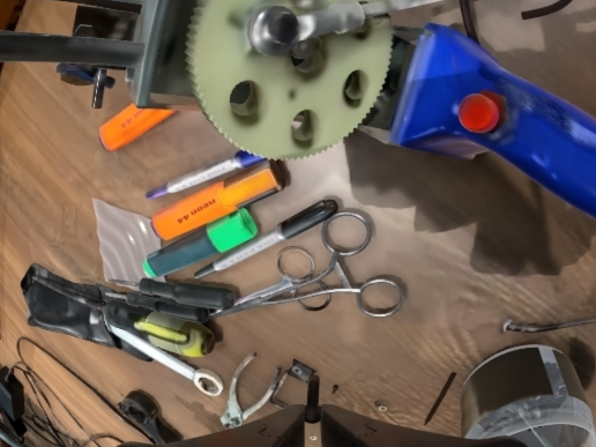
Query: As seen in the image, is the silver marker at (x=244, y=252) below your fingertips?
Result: No.
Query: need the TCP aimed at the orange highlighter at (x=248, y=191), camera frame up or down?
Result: I'd say up.
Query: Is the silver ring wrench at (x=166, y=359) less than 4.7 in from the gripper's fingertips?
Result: no
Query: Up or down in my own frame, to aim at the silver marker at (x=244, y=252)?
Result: That's a move up.
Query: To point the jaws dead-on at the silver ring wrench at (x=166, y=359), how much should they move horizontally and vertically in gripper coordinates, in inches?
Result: It's 6 in left and 3 in down in the gripper's frame.
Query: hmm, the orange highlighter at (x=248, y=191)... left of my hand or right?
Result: Confirmed: left.
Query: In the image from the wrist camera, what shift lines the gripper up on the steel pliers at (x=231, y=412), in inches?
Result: Shift it 3 in left and 5 in down.
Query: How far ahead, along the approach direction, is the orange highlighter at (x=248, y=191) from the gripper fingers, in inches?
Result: Roughly 5 in.
